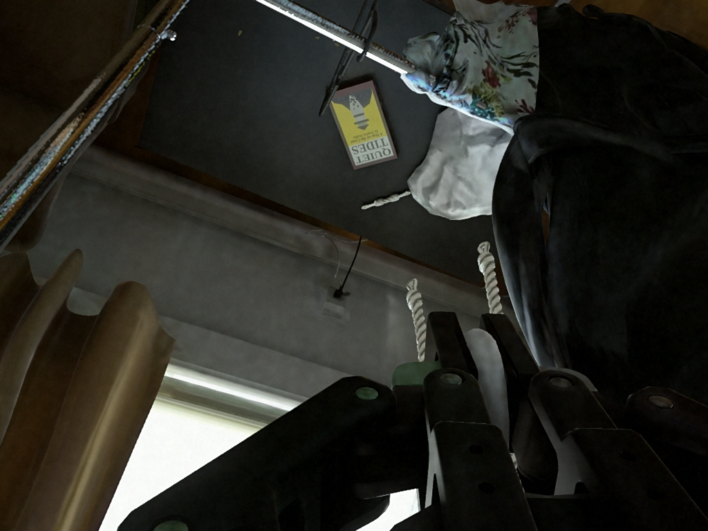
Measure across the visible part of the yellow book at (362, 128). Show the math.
Actual size ≈ 18.9 cm
Endpoints: (348, 83), (374, 163)
Apparent size = √((374 − 348)² + (163 − 83)²) = 84 px
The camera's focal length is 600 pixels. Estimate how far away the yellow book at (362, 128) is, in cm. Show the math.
Depth = focal length × actual size ÷ apparent size = 600 × 18.9 ÷ 84 = 135.0 cm
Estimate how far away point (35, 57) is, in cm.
122.5
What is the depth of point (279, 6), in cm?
71.3
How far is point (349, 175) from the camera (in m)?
1.375
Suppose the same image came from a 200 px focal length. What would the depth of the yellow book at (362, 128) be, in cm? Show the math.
Depth = focal length × actual size ÷ apparent size = 200 × 18.9 ÷ 84 = 45.0 cm
